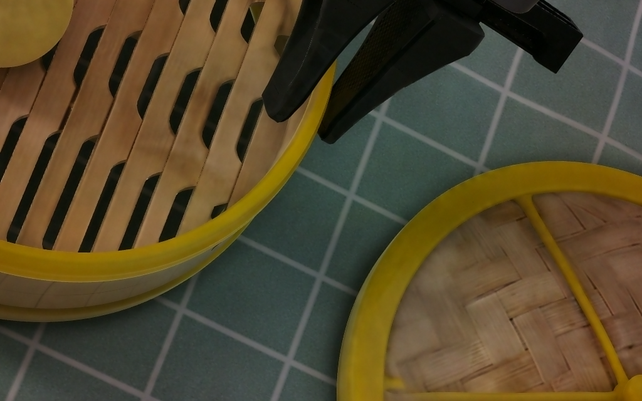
Query: Is the bamboo steamer near column 99, row 292 less than 60 centimetres out from the lens? Answer yes or no.
Result: no
Query: camera to the spot at pixel column 121, row 8 distance pls
Report lengths in cm.
Result: around 90.2 centimetres
Query: Tell me the distance between the camera and the spot at pixel column 556, row 321. Report lengths in cm.
Result: around 91.9 centimetres
Query: From the camera, how far is the spot at pixel column 78, row 318, in cm?
Result: around 87.6 centimetres
